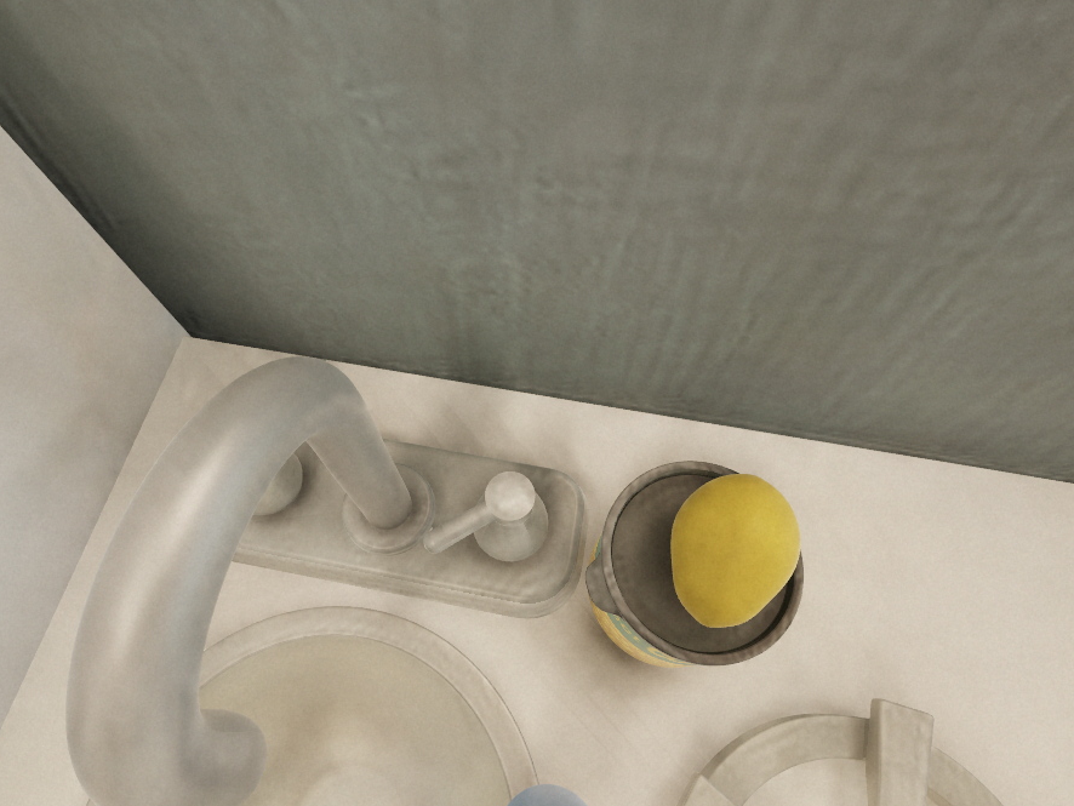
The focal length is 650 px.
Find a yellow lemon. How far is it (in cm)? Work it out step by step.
Position in the image: (736, 569)
Opposite edges: (678, 599), (783, 495)
Size in the image = sqrt((783 - 678)^2 + (599 - 495)^2) = 148 px
Physical size: about 4.2 cm
Depth = focal length * physical size / size in the image = 650 * 4.2 / 148 = 18.4 cm
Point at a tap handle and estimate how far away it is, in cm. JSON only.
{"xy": [502, 521], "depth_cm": 21.8}
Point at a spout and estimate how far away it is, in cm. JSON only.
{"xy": [172, 596], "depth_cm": 10.2}
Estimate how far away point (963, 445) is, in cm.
26.9
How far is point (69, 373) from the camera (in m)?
0.243
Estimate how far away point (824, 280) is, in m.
0.193
